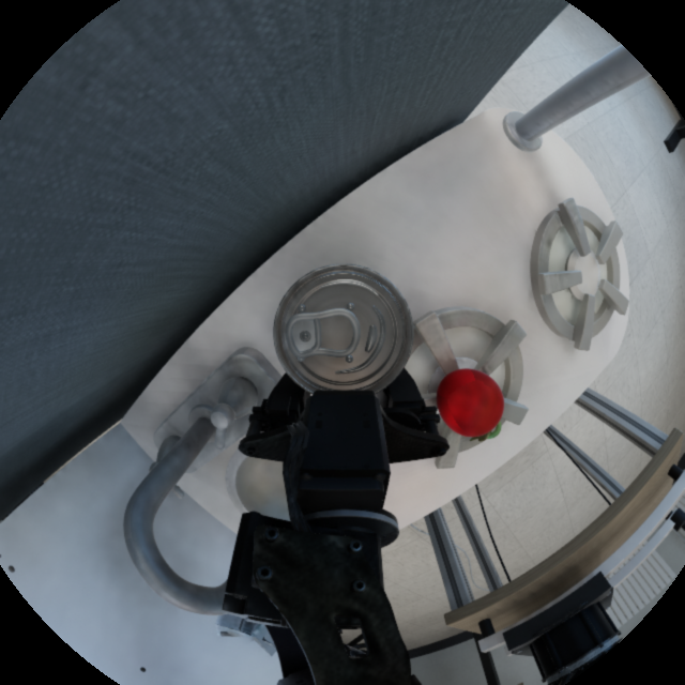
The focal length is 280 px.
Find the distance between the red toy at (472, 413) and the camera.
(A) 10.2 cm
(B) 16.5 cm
B
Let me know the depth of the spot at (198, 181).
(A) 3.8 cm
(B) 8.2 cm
B
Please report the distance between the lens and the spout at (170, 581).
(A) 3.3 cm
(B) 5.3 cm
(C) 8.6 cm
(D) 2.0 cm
C
